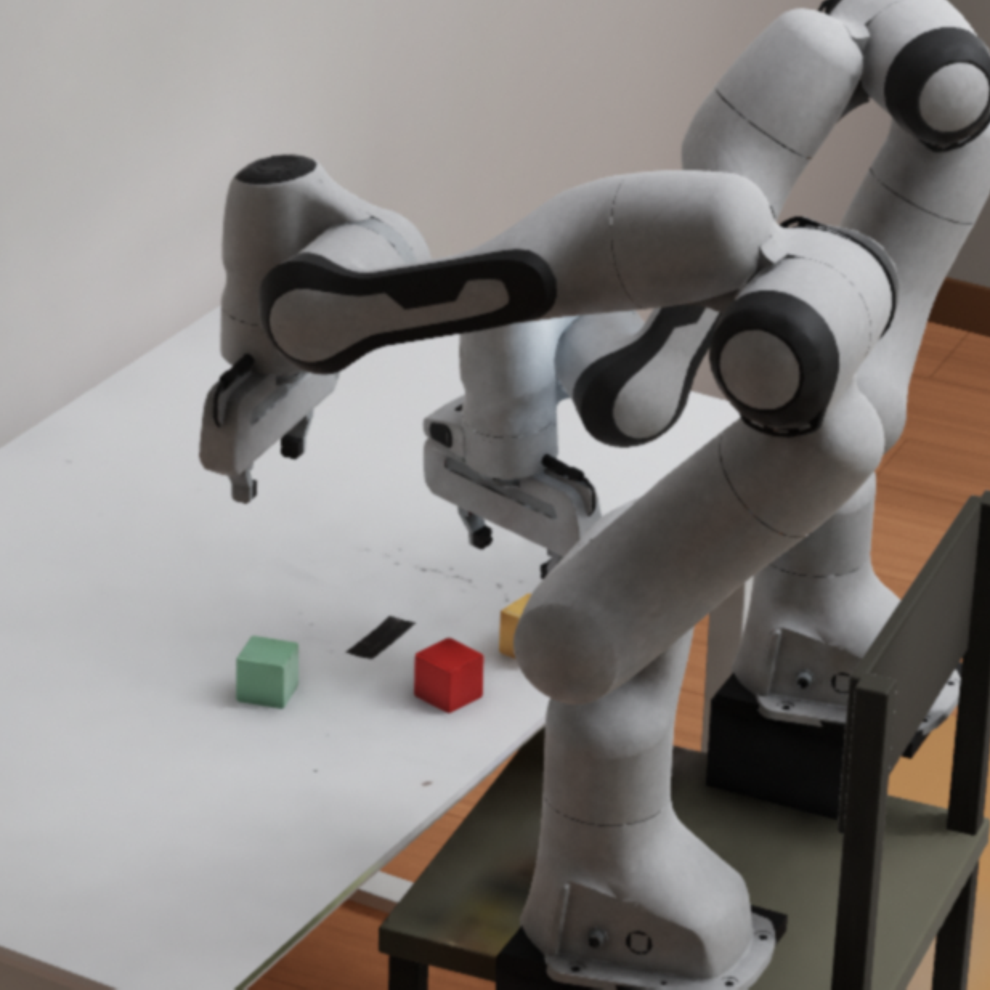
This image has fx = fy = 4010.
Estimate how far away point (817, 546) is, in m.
3.817
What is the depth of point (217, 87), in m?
4.406
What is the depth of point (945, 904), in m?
3.800
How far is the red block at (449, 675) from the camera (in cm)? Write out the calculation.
Real size ~ 6.4 cm
Endpoints: (414, 675), (482, 675)
Apparent size = 482 - 414 = 68 px
Depth = focal length * real size / apparent size = 4010 * 6.4 / 68 = 377.4 cm
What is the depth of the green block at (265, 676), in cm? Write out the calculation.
Real size ~ 6.4 cm
Endpoints: (261, 705), (272, 638)
Apparent size = sqrt((272 - 261)**2 + (705 - 638)**2) = 68 px
Depth = focal length * real size / apparent size = 4010 * 6.4 / 68 = 377.4 cm
